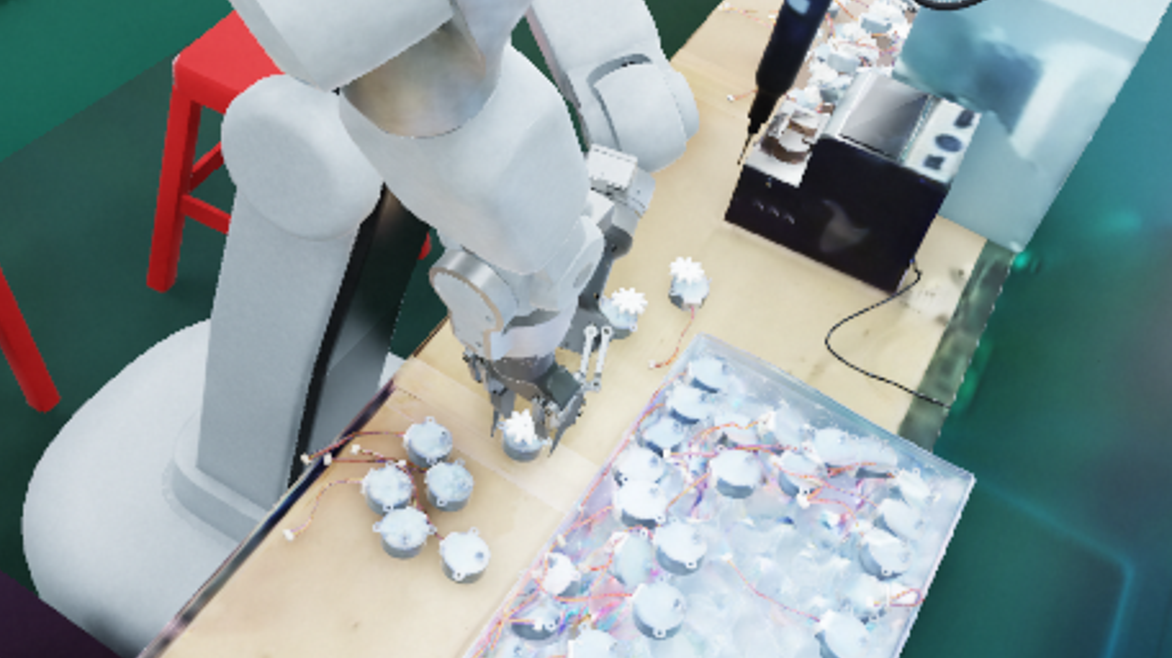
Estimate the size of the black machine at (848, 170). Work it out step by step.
Actual size ≈ 19.4 cm
Opposite edges: (810, 259), (890, 77)
Apparent size = √((890 - 810)² + (259 - 77)²) = 199 px
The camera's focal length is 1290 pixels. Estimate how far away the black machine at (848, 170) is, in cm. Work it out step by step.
Depth = focal length · actual size / apparent size = 1290 · 19.4 / 199 = 125.8 cm
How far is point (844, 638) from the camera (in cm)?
93.1
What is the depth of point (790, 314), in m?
1.259
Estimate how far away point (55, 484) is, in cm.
158.1
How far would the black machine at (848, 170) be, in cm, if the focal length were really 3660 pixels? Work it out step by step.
Depth = focal length · actual size / apparent size = 3660 · 19.4 / 199 = 356.8 cm
